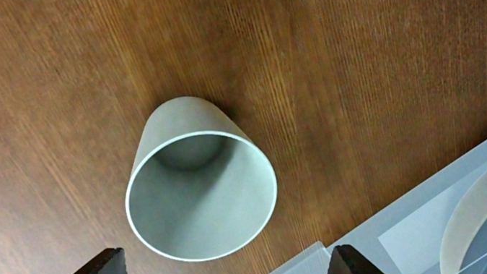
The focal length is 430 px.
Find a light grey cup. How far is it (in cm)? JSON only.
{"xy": [184, 161], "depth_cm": 29.5}
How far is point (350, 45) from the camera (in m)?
0.289
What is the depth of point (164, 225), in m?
0.242
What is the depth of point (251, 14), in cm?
26.5
